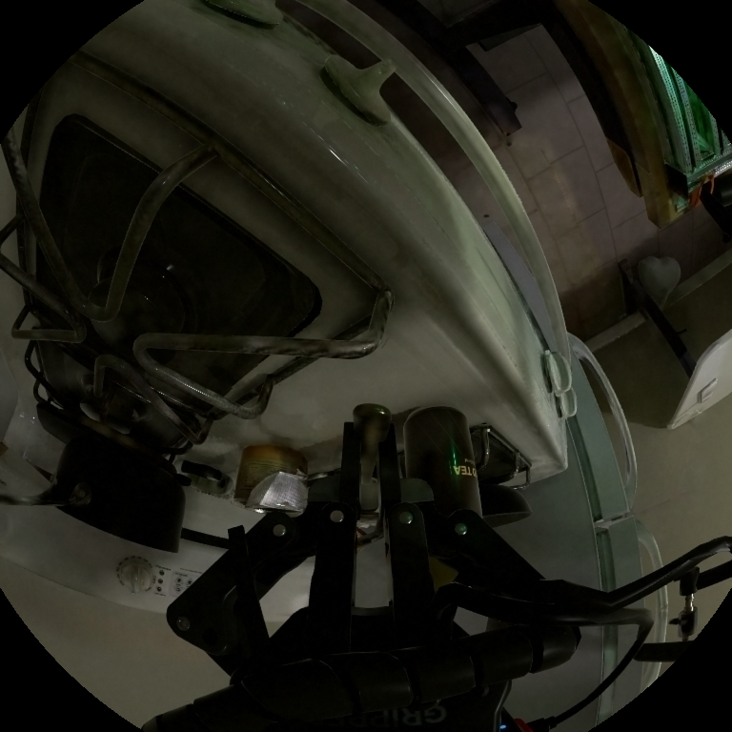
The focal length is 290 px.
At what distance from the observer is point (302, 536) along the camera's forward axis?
3.35 inches

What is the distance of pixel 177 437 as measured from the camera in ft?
1.04

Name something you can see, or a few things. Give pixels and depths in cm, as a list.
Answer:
- oven door handle [415,74]: 13.5 cm
- pot [99,500]: 16.3 cm
- grate [38,375]: 15.2 cm

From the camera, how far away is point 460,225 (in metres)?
0.17

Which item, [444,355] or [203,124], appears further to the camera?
[444,355]

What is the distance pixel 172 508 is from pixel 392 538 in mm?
268

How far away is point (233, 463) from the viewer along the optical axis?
37.2 cm

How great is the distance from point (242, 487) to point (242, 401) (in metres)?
0.12

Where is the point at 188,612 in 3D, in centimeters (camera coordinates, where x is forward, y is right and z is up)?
(5.5, -5.3, -7.4)

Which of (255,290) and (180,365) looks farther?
(180,365)

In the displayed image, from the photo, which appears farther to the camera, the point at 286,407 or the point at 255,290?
the point at 286,407

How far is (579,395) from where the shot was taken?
46.4 centimetres

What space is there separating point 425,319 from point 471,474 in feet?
0.39

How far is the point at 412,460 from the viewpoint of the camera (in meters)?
0.21

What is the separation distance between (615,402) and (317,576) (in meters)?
0.60

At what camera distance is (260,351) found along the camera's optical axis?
0.371 feet

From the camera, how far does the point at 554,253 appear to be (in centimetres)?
103.4

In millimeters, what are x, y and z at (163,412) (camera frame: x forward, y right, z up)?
(168, -139, -32)
